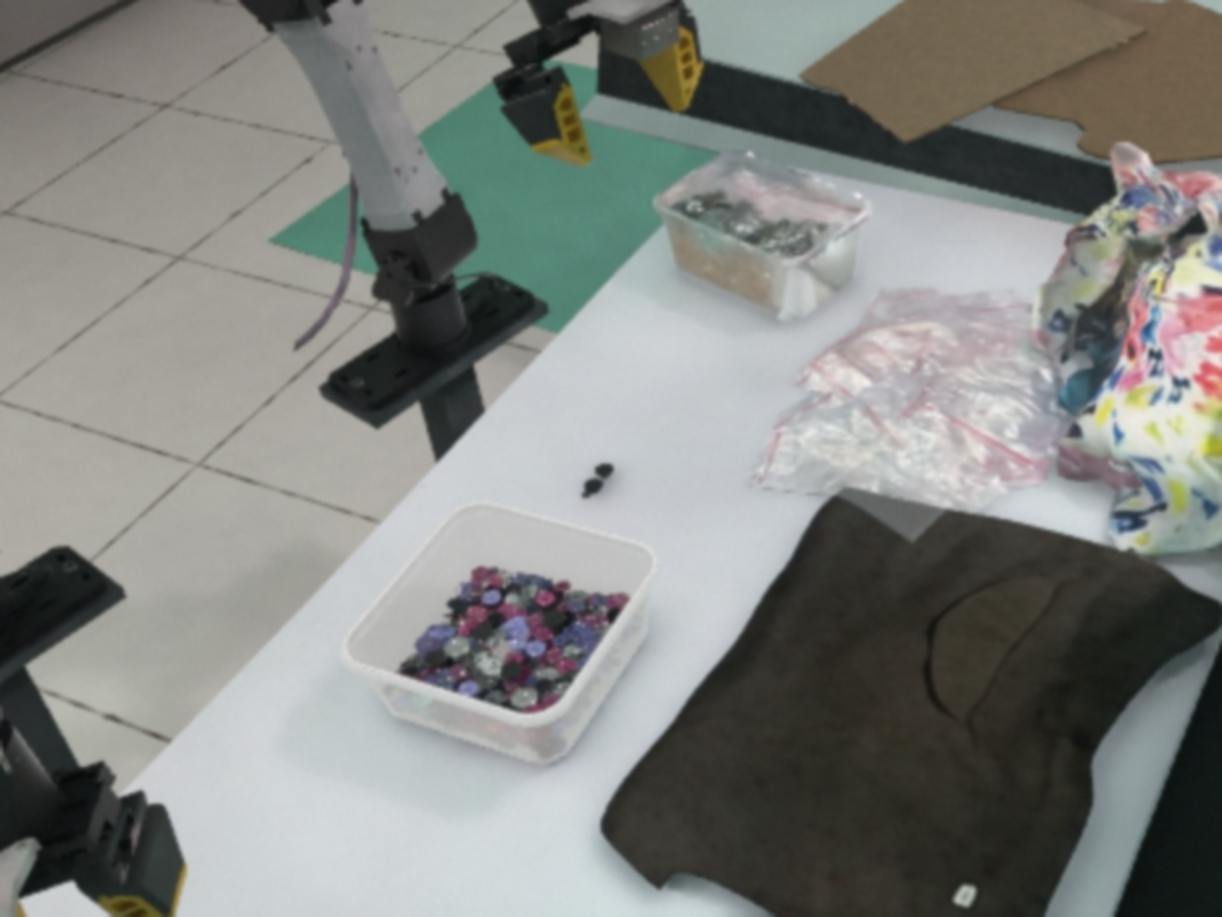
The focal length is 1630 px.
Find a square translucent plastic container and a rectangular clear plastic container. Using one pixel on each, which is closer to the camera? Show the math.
Square translucent plastic container: pixel (622, 562), depth ≈ 121.3 cm
Rectangular clear plastic container: pixel (762, 275), depth ≈ 150.5 cm
Comparison: 121.3 < 150.5
Closer: square translucent plastic container
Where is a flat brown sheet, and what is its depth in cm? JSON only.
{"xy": [983, 25], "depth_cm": 169.0}
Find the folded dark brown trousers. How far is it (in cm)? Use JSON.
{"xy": [807, 762], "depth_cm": 109.9}
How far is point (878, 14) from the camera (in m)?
1.784
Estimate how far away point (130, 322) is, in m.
2.137
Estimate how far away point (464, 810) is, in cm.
111.1
